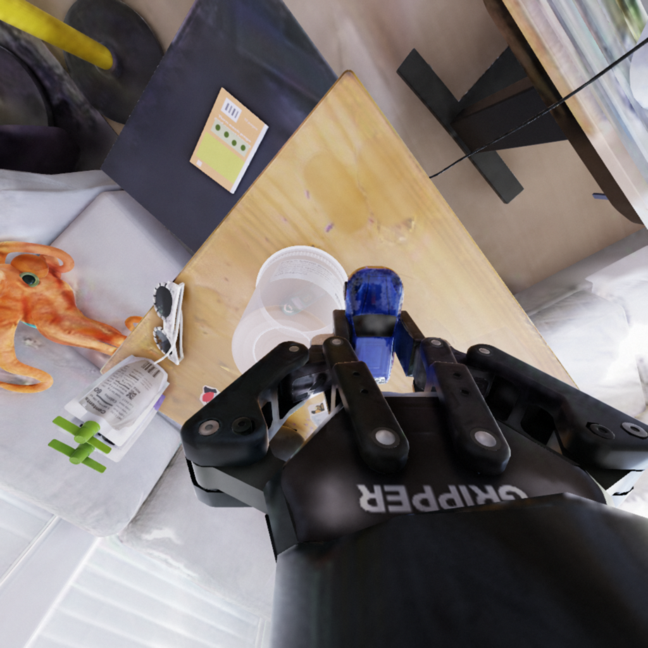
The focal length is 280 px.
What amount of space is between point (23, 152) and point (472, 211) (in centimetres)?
156.7

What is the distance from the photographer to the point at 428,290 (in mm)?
342

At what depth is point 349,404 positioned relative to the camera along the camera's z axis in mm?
81

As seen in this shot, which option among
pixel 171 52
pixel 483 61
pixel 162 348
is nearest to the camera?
pixel 162 348

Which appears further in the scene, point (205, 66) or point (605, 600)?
point (205, 66)

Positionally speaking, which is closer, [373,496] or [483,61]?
[373,496]

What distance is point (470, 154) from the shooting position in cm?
52.6

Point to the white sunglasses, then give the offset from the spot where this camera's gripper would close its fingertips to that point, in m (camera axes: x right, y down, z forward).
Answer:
(162, 295), offset (-0.226, -0.036, 0.180)

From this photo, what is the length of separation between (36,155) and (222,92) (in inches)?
28.84

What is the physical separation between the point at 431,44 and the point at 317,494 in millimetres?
1339

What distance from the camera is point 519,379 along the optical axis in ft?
0.340

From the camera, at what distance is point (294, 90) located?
0.683 metres

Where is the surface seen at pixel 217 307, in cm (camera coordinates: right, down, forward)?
(-13.8, -2.2, 36.6)

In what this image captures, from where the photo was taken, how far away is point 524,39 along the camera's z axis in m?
0.451

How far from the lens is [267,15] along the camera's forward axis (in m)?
0.624

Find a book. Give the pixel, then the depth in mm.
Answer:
[228, 161], 750 mm

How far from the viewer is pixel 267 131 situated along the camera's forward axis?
28.50 inches

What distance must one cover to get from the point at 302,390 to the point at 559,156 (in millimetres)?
1442

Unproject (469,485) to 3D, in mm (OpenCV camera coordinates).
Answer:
(34, 38, 66)
